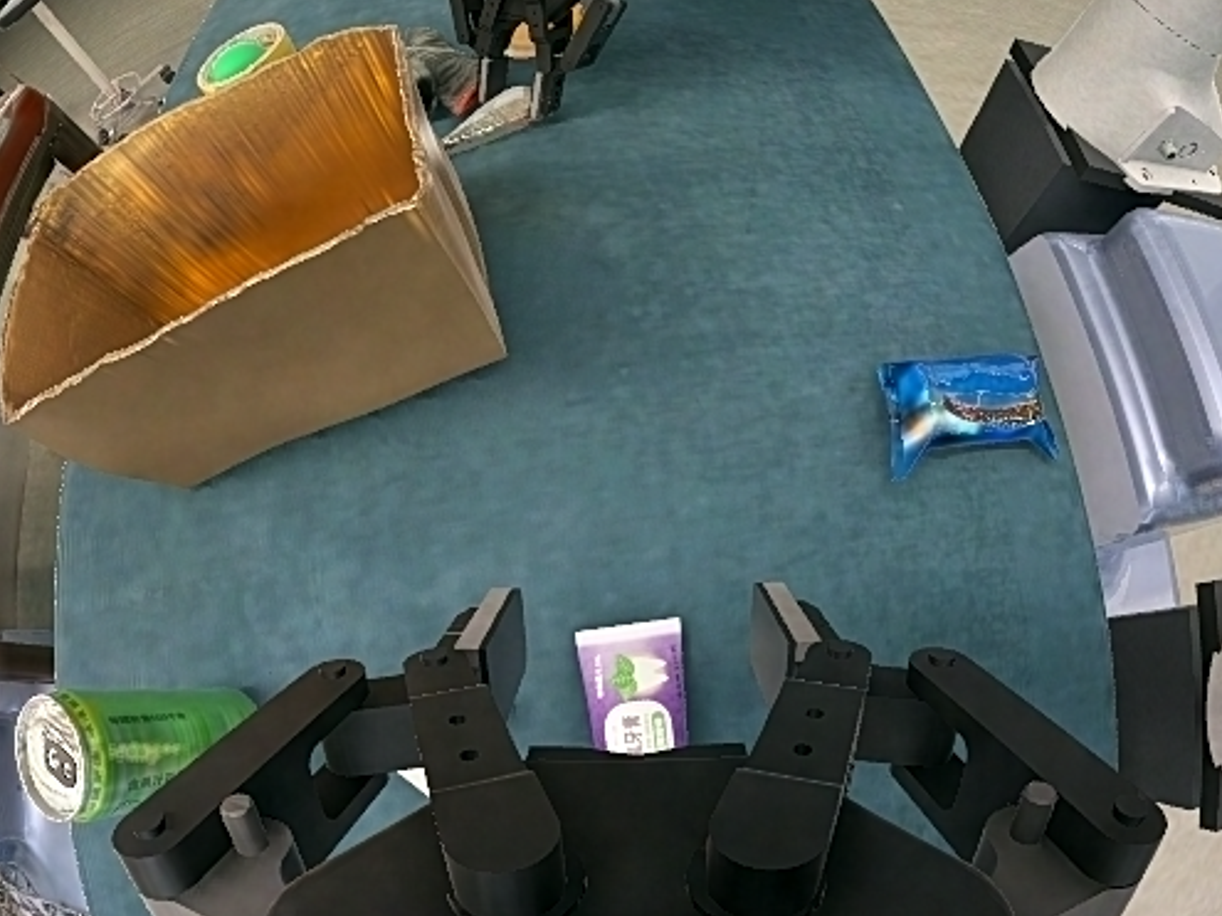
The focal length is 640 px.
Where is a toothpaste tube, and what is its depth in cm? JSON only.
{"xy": [630, 702], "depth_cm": 29.4}
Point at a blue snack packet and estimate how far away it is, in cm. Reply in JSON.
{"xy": [922, 398], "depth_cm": 29.7}
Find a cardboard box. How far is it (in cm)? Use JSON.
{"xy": [354, 235], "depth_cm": 19.8}
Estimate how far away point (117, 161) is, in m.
0.216
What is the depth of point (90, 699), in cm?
19.7
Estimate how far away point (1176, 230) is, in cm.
32.0
